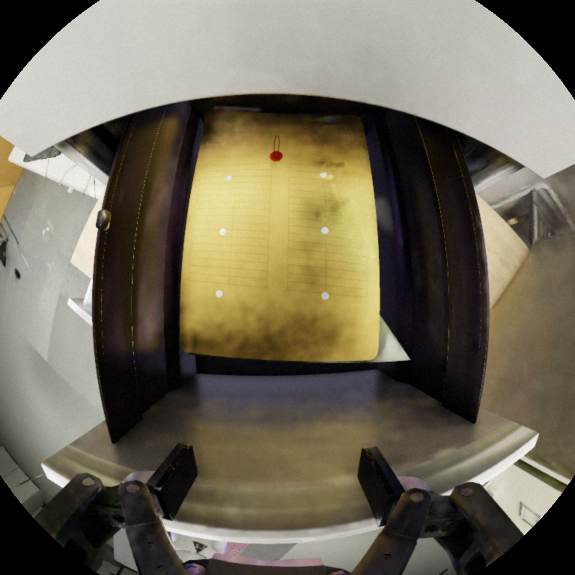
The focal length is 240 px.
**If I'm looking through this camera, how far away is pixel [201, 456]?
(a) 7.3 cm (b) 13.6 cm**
(b)

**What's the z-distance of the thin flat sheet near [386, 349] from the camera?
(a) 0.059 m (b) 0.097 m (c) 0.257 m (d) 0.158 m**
(c)

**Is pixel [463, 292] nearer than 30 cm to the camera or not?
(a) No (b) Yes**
(b)

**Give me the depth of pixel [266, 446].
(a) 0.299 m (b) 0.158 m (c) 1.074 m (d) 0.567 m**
(b)

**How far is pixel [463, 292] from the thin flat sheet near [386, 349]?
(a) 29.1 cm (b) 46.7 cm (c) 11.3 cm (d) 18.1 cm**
(c)

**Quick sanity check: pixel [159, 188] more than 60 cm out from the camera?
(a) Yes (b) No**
(b)

